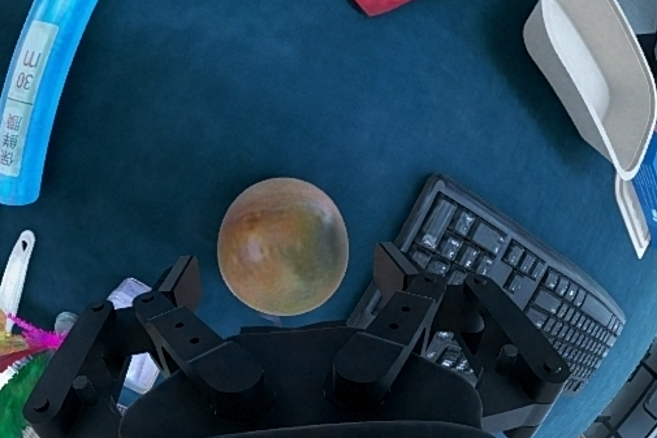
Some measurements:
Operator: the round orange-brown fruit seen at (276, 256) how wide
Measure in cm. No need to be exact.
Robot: Approximately 7 centimeters
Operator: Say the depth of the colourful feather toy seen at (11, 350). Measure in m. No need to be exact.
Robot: Approximately 0.17 meters
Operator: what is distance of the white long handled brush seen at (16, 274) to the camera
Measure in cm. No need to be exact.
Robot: Approximately 20 centimeters
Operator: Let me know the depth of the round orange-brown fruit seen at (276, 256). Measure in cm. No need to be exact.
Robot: Approximately 15 centimeters
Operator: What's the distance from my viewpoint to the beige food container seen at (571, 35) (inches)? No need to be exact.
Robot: Approximately 7 inches
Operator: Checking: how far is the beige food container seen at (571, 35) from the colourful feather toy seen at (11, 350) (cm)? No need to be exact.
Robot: Approximately 54 centimeters
